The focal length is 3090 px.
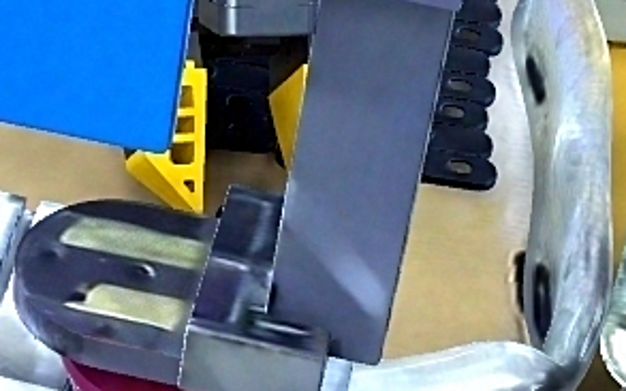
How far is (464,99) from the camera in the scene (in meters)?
1.404

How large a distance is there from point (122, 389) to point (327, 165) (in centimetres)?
9.6

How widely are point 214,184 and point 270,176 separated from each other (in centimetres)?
2.6

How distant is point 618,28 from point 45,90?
89.1 centimetres

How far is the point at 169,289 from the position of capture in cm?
85.6

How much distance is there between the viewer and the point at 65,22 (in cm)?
68.6

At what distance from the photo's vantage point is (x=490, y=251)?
1330 millimetres

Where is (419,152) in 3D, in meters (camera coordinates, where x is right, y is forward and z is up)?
(0.027, 0.792, 0.011)

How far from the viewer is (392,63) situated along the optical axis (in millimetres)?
776

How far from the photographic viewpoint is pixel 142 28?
0.684 m

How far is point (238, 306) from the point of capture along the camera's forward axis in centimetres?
83.5

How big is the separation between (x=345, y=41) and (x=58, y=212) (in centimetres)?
13.6

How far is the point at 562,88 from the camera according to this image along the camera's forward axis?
140.7 centimetres

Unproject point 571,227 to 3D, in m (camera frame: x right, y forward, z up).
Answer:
(0.111, 1.327, -0.014)

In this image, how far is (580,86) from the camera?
1.398 metres

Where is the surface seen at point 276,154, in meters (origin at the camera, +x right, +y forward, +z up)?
(-0.016, 1.355, 0.018)
